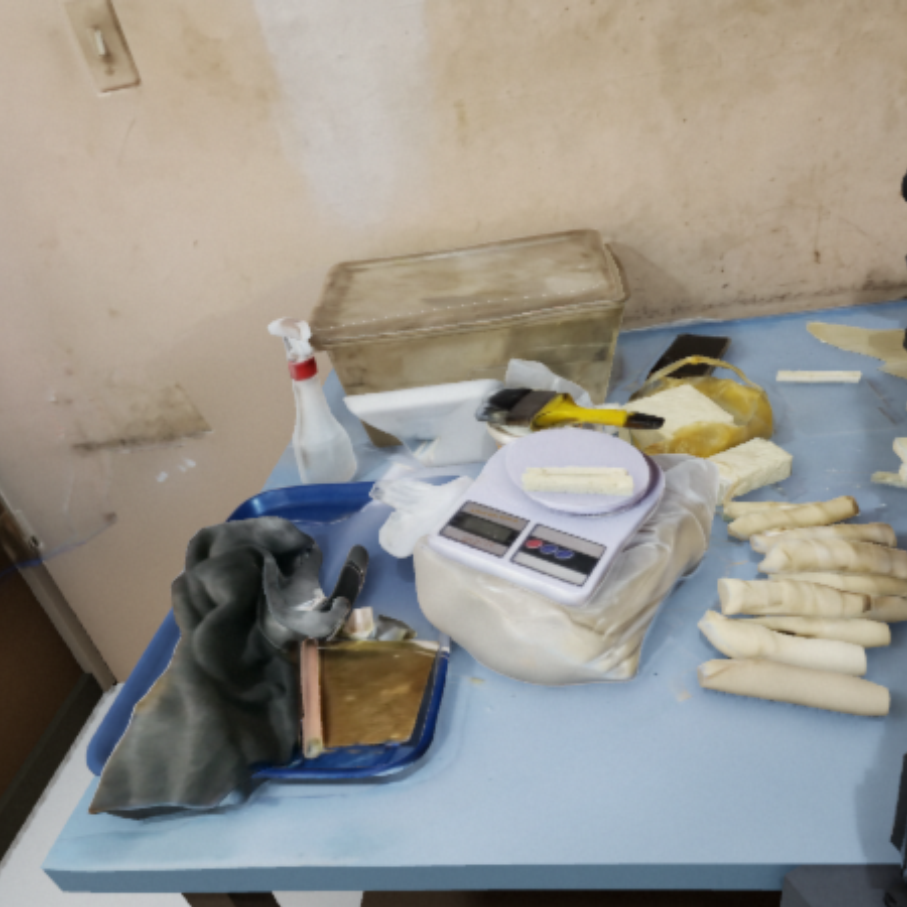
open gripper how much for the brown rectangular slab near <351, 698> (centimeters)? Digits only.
10.7
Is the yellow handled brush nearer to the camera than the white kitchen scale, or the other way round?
white kitchen scale
